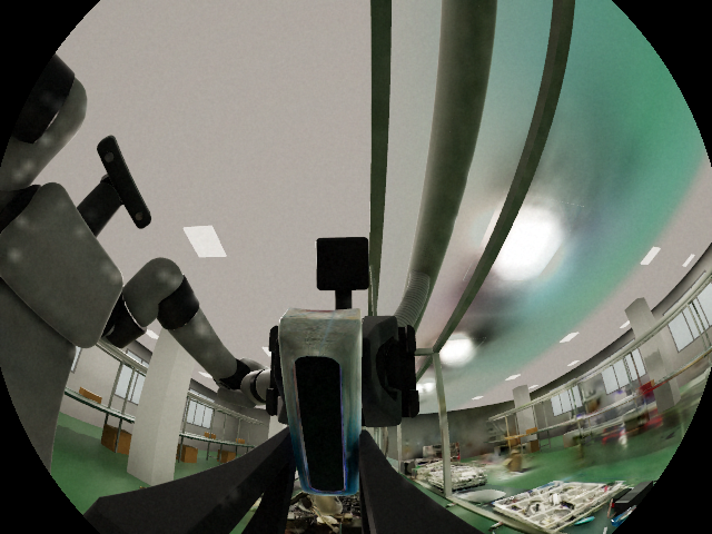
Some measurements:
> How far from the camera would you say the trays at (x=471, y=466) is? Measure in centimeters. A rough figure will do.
111 cm
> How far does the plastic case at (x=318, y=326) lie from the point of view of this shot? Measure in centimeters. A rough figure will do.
7 cm
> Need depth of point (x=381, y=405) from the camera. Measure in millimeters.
97 mm
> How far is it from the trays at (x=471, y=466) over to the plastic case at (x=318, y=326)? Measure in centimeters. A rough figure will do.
175 cm
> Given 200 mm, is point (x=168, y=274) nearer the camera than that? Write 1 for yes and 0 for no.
0
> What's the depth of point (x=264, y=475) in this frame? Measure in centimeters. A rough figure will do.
5 cm
